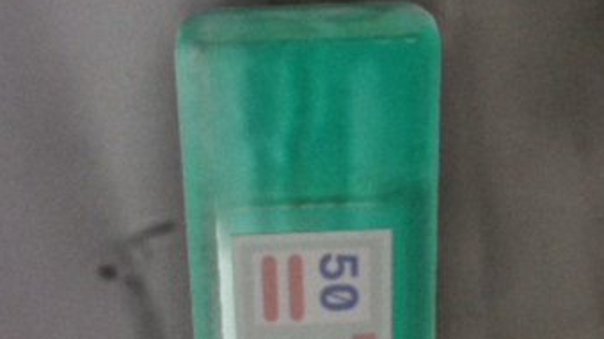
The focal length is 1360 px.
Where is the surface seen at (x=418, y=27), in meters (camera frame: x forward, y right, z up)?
(0.126, 0.011, 0.013)

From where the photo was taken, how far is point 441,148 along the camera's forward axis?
0.141 metres

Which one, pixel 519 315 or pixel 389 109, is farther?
pixel 519 315

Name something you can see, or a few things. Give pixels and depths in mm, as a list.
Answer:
- green lighter (311, 311): 136 mm

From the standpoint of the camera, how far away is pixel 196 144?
12.8 cm

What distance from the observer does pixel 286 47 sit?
0.408ft

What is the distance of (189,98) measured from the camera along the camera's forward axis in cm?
12.7

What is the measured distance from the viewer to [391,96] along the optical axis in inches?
4.99

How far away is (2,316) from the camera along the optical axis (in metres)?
0.149

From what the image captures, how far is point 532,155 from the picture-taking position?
142mm

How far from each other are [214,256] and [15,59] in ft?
0.092

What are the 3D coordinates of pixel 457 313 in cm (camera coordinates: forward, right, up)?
(15.1, 1.7, -1.6)

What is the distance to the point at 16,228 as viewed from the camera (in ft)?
0.472

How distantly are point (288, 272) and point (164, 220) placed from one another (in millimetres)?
17
